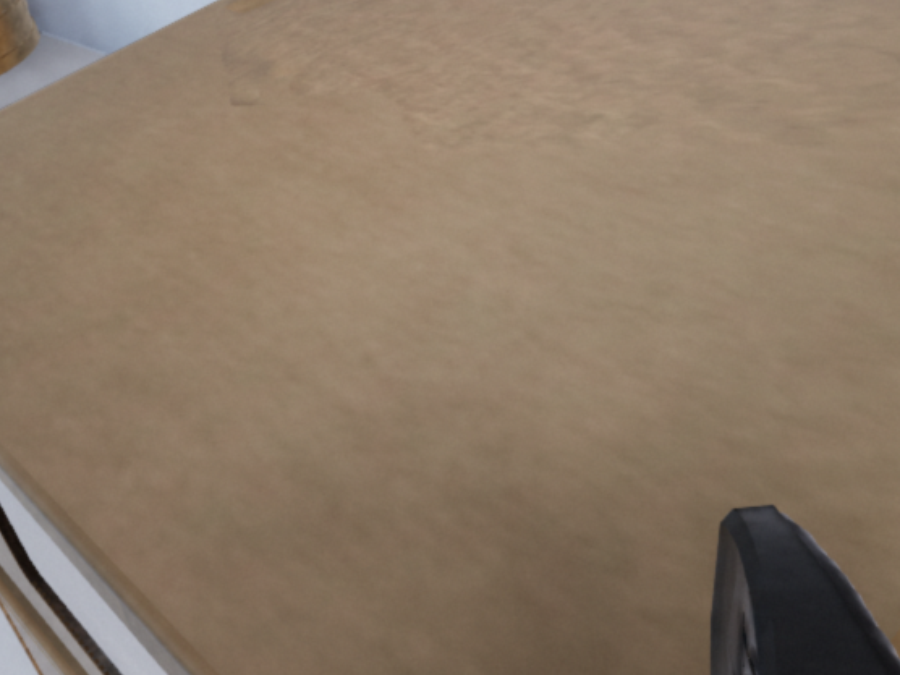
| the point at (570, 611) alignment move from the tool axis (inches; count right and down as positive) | -0.7, +1.4 |
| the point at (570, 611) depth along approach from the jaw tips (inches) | 1.8 |
